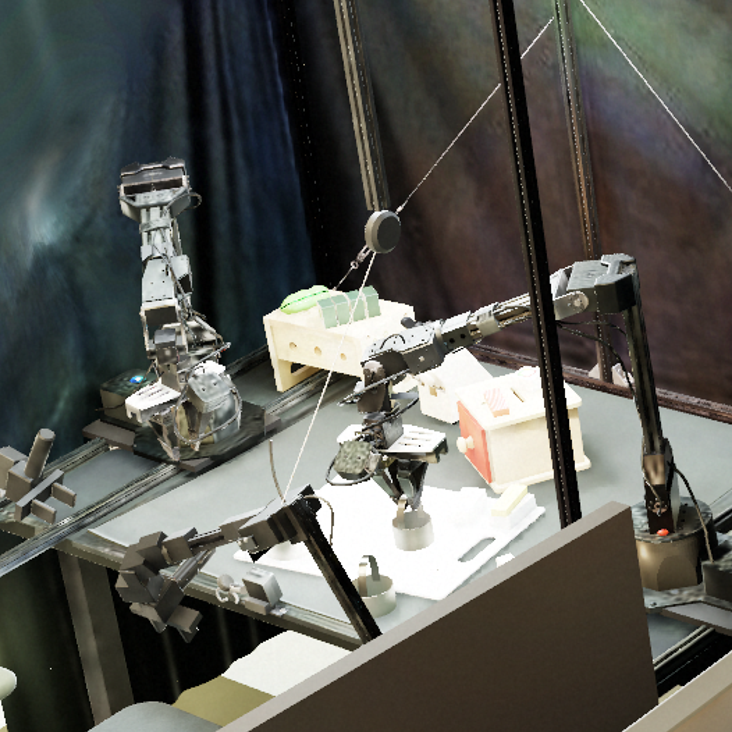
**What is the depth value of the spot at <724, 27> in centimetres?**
416

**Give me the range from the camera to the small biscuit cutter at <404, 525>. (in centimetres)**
403

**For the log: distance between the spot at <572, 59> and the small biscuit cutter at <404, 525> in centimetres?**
78

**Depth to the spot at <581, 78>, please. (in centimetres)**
440

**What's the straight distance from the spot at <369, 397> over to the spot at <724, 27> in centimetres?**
74

